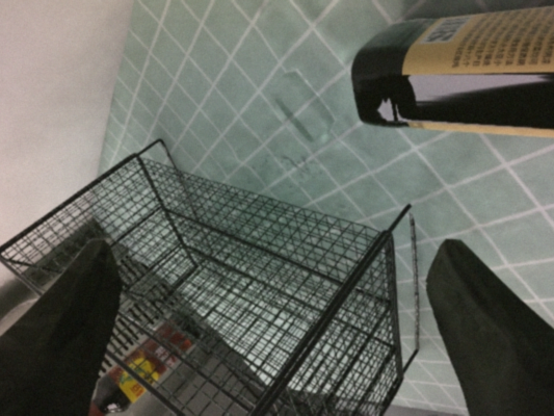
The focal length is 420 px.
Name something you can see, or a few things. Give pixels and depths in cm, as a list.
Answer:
- black wire rack (319, 325): 27.8 cm
- dark seasoning bottle (397, 70): 21.8 cm

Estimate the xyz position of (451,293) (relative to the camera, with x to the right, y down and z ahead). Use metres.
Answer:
(0.048, 0.024, 0.118)

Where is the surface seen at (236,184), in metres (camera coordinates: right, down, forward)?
(-0.049, -0.028, 0.500)

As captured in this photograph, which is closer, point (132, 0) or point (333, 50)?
point (333, 50)

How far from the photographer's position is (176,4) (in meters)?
0.379

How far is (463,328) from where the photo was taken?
11.3 centimetres

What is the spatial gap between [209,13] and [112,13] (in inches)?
4.60

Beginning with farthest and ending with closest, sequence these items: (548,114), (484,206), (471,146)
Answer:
(484,206) → (471,146) → (548,114)

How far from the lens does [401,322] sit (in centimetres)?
47.9

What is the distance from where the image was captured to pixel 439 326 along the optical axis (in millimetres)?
128

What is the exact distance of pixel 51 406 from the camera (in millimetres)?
87

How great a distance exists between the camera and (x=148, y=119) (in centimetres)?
54.6

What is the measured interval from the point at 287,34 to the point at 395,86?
133 millimetres

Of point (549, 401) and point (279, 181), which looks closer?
point (549, 401)

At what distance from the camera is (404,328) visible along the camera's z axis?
1.579ft

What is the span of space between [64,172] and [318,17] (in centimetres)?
53.1

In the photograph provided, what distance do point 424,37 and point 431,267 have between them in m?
0.141

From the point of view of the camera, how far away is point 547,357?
9.0 cm
